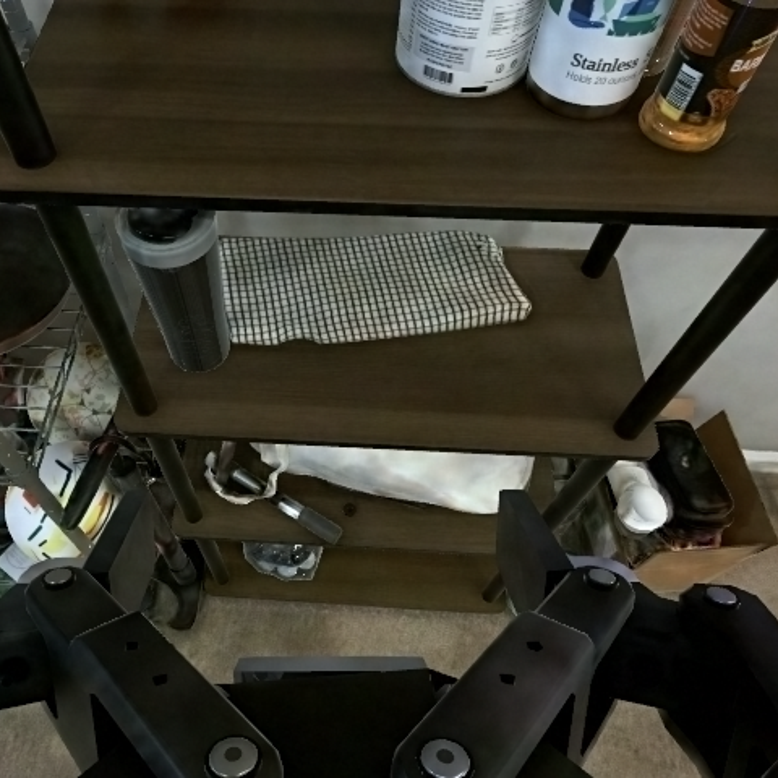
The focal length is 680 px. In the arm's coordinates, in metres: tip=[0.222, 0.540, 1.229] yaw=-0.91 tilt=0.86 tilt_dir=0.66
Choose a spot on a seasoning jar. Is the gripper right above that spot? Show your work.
Seasoning jar: pixel (712, 28)
Spot straight below the gripper: (318, 749)
Gap right in the image ≈ 0.232 m
Gap up in the image ≈ 0.319 m
Image right, in the arm's axes = (cos(yaw), sin(yaw)) = (cos(-0.91), sin(-0.91)) = (0.614, -0.790)
Image up, in the arm's axes = (-sin(yaw), cos(yaw)) = (0.790, 0.614)
Move = gap right × image right + gap up × image up = 0.232 × (0.614, -0.790) + 0.319 × (0.790, 0.614) = (0.394, 0.013) m
Target = tip + move = (0.222, 0.540) + (0.394, 0.013) = (0.616, 0.553) m
Distance to move = √(0.394² + 0.013²) = 0.394 m
Lined up (within 0.02 m)? 0.394 ≥ 0.02, so no
